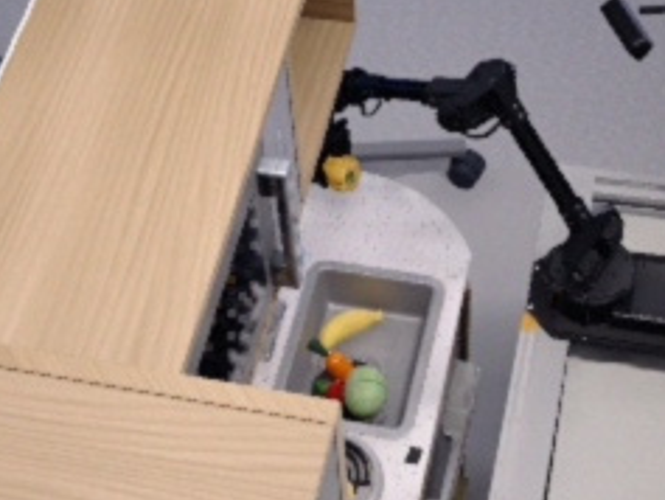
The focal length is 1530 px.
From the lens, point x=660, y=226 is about 2.1 m away.
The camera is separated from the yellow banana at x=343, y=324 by 2.1 m.
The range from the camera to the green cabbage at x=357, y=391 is 2.0 m.
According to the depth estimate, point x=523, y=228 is 2.8 m from the camera.
